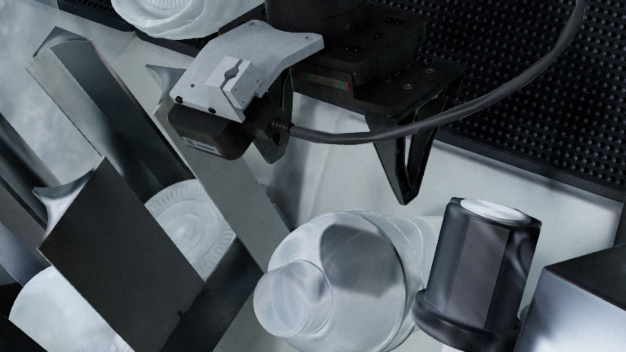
Input: Which is closer to where the photo was taken from, the spot at (466, 121) or the spot at (579, 347)?
Output: The spot at (579, 347)
Input: Which is closer to where the photo was taken from, the spot at (174, 314) or the spot at (310, 19)?
Output: The spot at (310, 19)
Input: Report the depth value at the spot at (201, 271).
Output: 90.0 centimeters
Input: If I'm looking through this camera, how far away is the spot at (160, 275)?
Output: 83.8 centimeters
